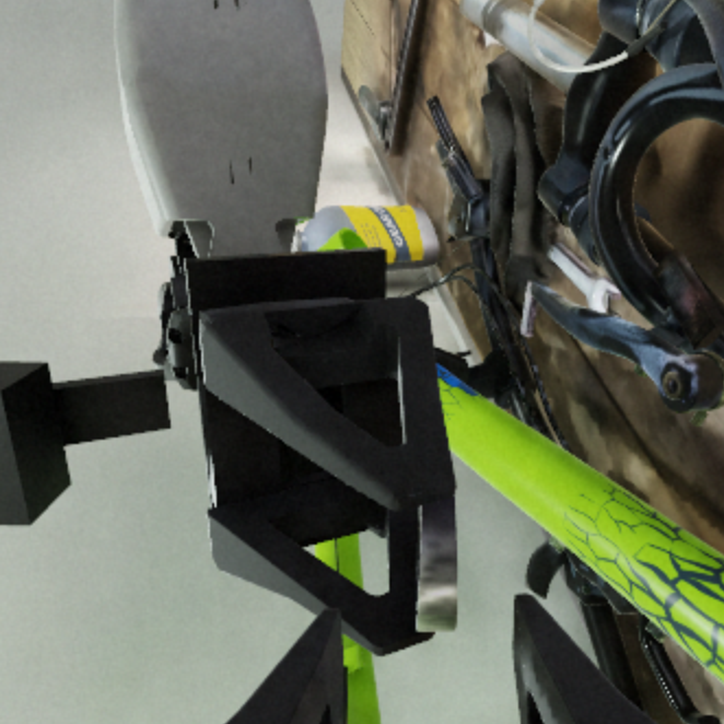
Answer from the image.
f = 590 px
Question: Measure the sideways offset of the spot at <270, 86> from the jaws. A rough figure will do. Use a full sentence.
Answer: To line the gripper up with the spot at <270, 86>, it needs to move 7cm to the left.

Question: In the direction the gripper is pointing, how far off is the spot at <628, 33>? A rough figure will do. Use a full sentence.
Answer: Depth-wise, along the approach, the spot at <628, 33> lies in front of the fingers by 25cm.

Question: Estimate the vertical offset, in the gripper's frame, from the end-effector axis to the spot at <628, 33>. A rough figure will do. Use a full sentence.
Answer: Aligning the fingers with the spot at <628, 33>, as seen in the wrist camera, takes a vertical move of 14cm up.

